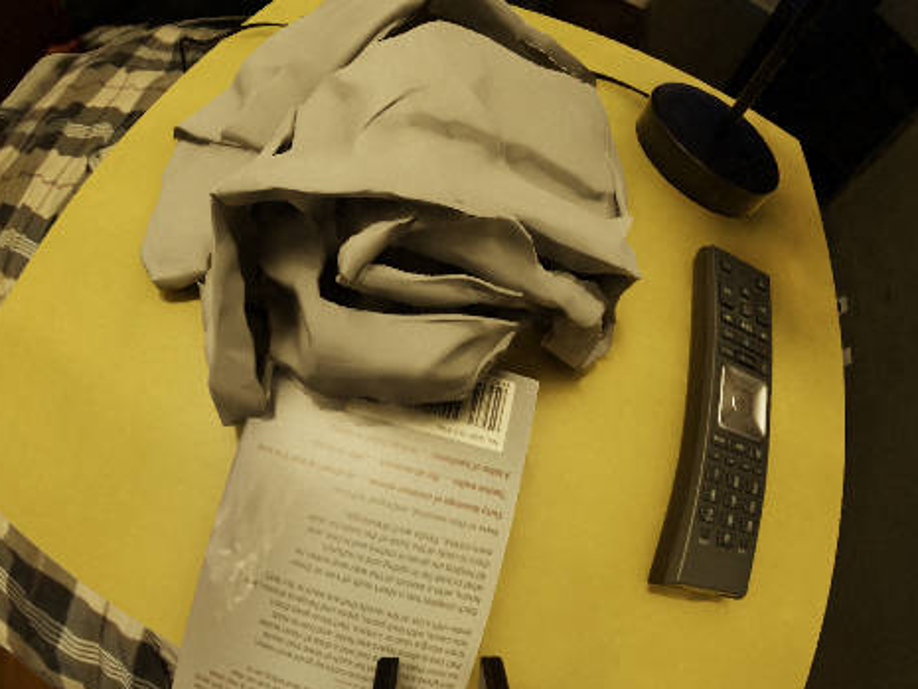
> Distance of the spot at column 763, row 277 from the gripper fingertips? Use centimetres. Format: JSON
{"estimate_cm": 26.9}
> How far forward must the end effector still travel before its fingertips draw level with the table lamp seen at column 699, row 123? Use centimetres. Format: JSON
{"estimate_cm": 14.2}
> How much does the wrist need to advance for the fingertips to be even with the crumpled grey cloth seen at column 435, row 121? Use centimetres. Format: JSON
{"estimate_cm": 1.9}
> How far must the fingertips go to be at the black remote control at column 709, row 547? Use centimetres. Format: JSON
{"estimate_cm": 13.2}
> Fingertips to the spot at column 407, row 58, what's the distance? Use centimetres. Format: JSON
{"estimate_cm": 21.0}
